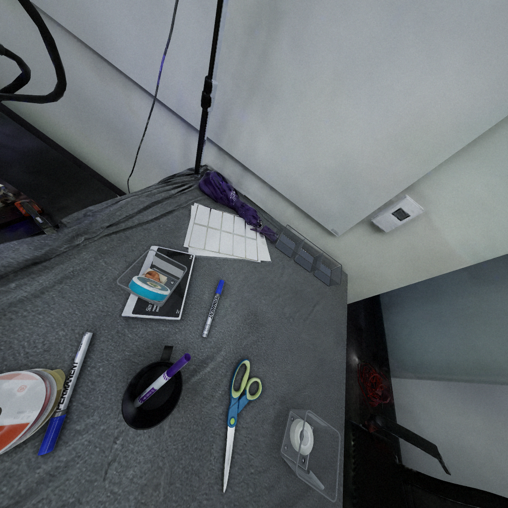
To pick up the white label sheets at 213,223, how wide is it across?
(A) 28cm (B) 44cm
(A)
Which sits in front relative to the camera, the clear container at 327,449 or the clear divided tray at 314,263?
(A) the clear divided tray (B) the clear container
(B)
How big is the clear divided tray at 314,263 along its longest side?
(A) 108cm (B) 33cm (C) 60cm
(B)
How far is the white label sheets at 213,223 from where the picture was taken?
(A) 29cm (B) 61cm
(B)
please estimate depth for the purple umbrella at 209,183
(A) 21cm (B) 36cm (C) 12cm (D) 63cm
(D)
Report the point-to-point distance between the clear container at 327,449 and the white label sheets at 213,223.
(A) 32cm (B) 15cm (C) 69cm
(C)
